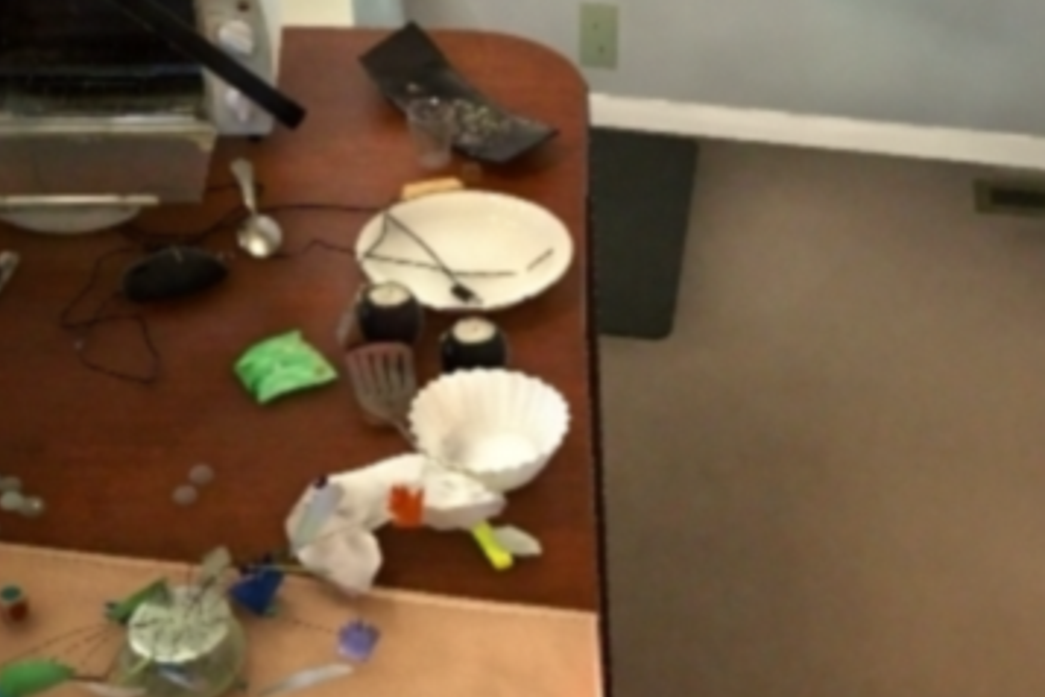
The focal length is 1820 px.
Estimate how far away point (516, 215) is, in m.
1.940
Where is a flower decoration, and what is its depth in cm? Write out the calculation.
Location: (182, 631)
Endpoints: (149, 586), (214, 696)
Size in pixels = sqrt((214 - 149)^2 + (696 - 586)^2) = 128 px
Actual size ≈ 9.7 cm
Depth = focal length * actual size / size in pixels = 1820 * 9.7 / 128 = 137.9 cm
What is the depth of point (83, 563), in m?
1.514
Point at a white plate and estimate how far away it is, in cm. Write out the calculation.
Location: (487, 235)
Endpoints: (357, 251), (570, 251)
Size in pixels = 570 - 357 = 213 px
Actual size ≈ 21.7 cm
Depth = focal length * actual size / size in pixels = 1820 * 21.7 / 213 = 185.4 cm
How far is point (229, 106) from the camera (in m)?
2.016
